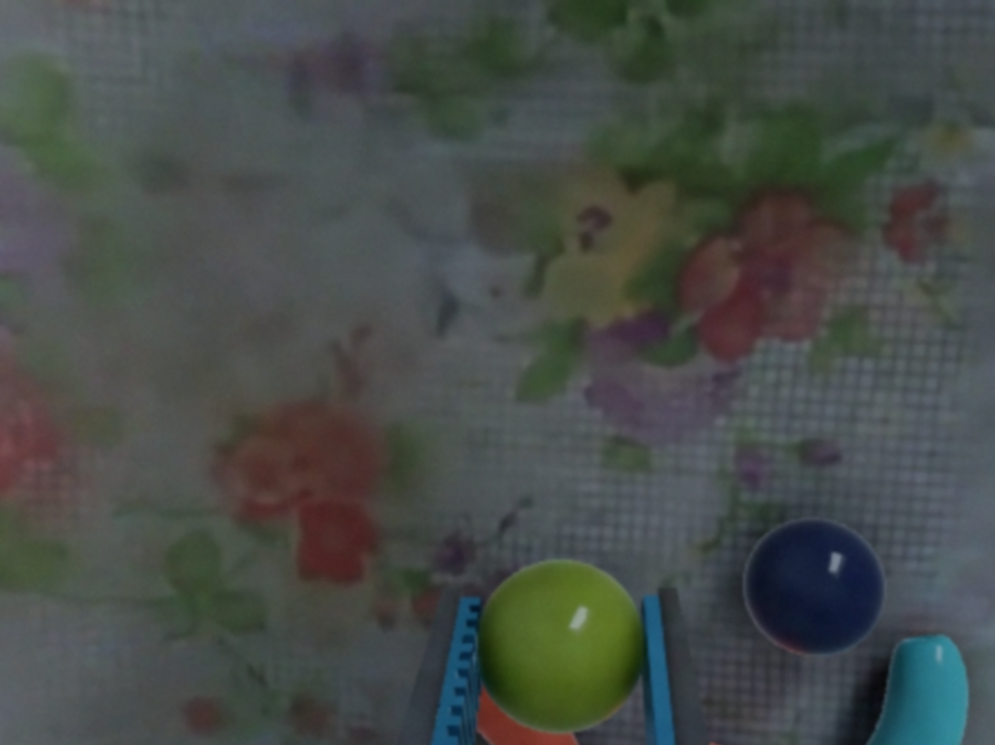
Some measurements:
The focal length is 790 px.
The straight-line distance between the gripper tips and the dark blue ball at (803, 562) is 58mm.
